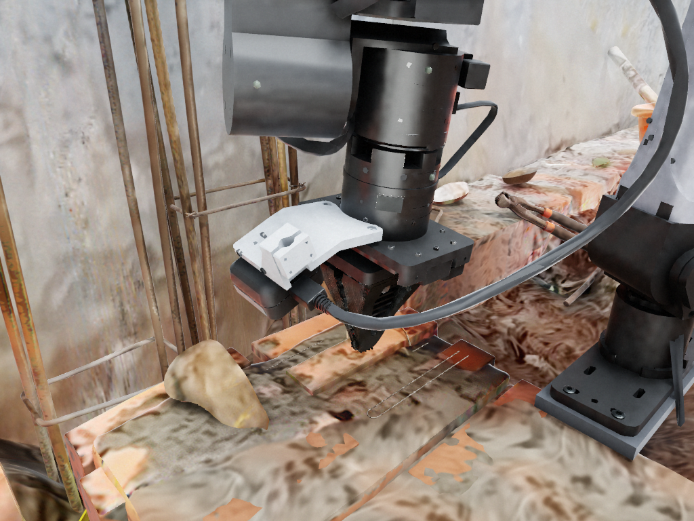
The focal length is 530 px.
depth gap the flat oval stone near column 525, row 175 vs the brown stone near column 203, row 384:
20.0 in
the flat oval stone near column 525, row 175 to the rusty steel rebar cage near column 296, row 189 straight line:
20.0 in
depth to the rusty steel rebar cage near column 296, row 189:
22.9 in
the brown stone near column 203, row 384 distance from the spot at pixel column 178, row 6:
12.5 in
shallower of the spot at pixel column 161, row 187 and the spot at pixel column 308, row 126:
The spot at pixel column 308, row 126
depth to the spot at pixel column 666, row 232:
14.6 in
nearest pick (the spot at pixel column 583, row 36, the spot at pixel column 324, row 383):
The spot at pixel column 324, row 383
camera-to-spot at pixel column 178, row 6 distance:
17.6 in
